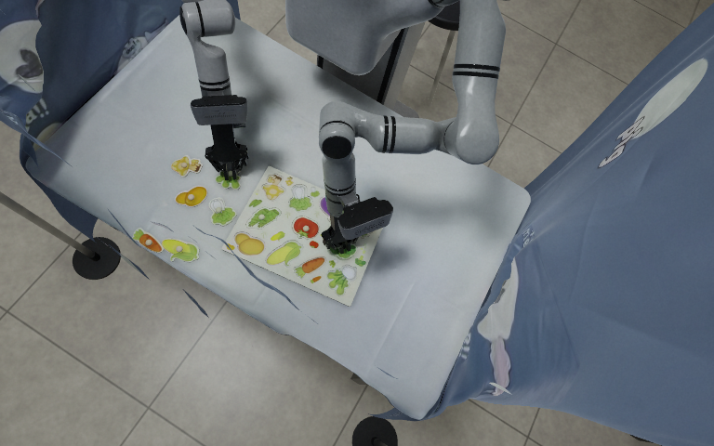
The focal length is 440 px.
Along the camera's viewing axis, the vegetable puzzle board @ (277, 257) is 0.94 m out.
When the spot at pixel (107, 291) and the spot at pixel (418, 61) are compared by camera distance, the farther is the spot at pixel (418, 61).
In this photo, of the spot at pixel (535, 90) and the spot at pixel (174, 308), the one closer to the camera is the spot at pixel (174, 308).
